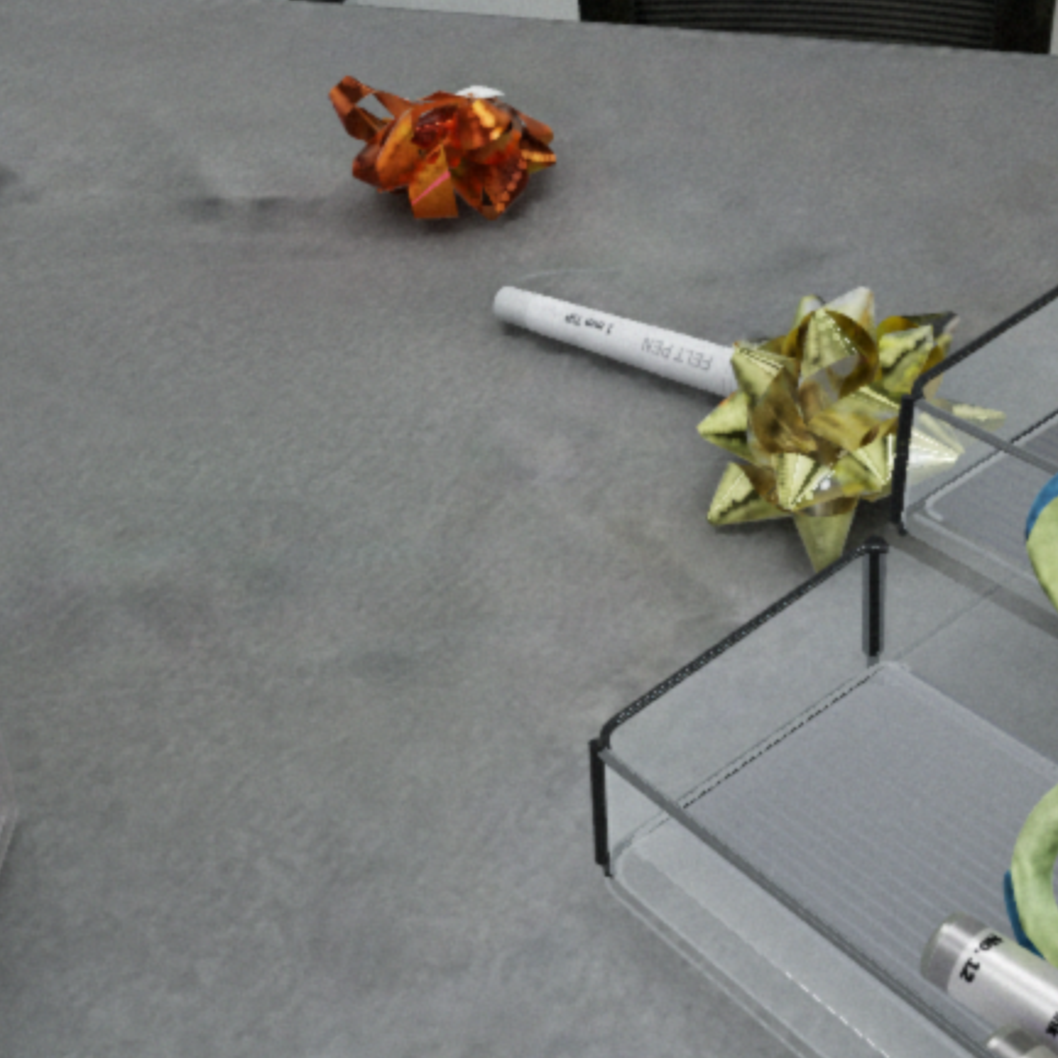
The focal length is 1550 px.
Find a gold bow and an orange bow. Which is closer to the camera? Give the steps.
Gold bow: at (819, 402), depth ≈ 35.8 cm
Orange bow: at (442, 165), depth ≈ 47.1 cm
Comparison: 35.8 < 47.1
Closer: gold bow
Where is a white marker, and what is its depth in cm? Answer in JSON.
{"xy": [608, 329], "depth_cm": 41.1}
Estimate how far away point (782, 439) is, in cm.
36.6
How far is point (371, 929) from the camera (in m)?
0.28
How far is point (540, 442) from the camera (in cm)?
39.4
